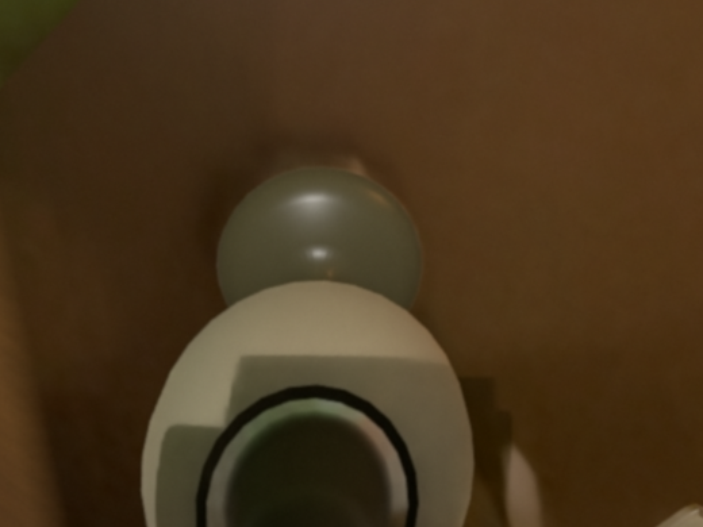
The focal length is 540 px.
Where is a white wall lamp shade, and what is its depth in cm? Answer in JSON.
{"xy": [350, 469], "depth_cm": 11.6}
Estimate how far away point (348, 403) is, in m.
0.135
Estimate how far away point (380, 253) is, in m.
0.269
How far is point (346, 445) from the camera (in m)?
0.125
